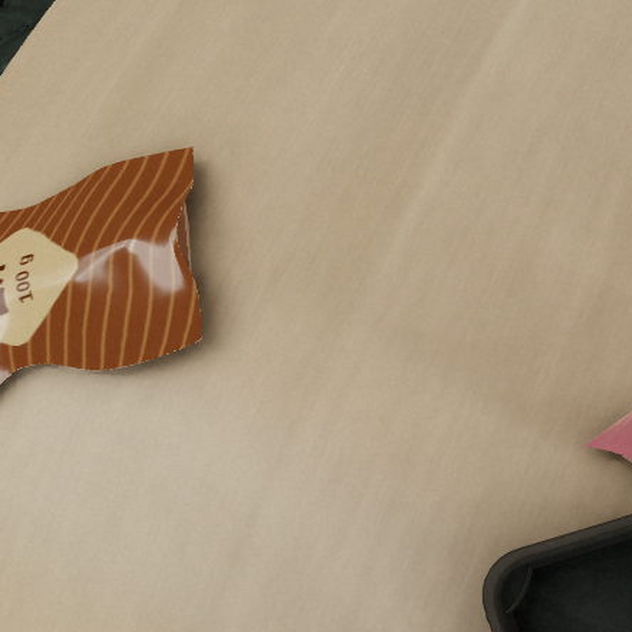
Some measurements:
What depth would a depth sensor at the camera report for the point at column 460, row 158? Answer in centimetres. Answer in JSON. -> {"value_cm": 34.3}
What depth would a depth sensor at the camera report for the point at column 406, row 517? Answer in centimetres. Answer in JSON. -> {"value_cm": 29.4}
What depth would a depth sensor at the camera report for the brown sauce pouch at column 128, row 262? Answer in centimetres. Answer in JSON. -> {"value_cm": 32.1}
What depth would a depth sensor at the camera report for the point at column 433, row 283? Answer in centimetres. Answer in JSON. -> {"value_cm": 32.4}
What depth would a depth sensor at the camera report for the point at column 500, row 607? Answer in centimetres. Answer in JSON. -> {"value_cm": 25.0}
